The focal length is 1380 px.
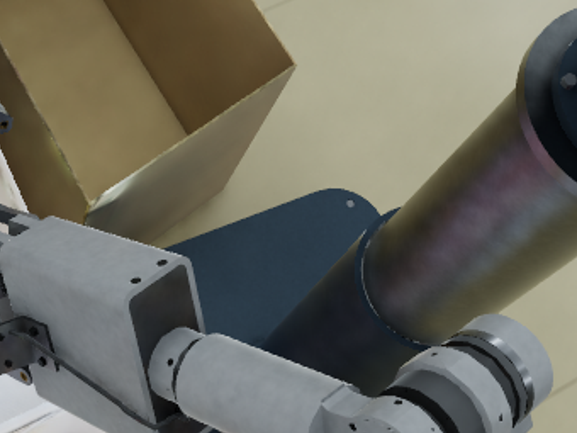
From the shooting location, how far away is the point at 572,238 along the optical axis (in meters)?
1.078

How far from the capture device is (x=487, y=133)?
1.088 m

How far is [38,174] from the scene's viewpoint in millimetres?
1833

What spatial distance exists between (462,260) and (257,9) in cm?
77.8

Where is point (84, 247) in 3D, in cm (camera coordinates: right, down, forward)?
(-9.7, 1.4, 64.8)

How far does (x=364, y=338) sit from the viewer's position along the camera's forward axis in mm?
1378

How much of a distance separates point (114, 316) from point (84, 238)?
59mm

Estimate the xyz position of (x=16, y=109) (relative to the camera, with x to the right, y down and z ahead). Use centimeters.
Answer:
(-35.8, -14.1, 179.9)

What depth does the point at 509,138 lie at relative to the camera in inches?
41.10

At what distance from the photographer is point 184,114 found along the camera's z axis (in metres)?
2.233

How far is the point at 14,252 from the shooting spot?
0.657 metres

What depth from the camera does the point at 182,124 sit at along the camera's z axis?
2.258 meters

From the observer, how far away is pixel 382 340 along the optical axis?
1354mm

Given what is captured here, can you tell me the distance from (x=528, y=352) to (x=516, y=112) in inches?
18.49

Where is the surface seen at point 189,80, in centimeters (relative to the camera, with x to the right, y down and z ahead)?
(-15.5, -21.2, 215.5)
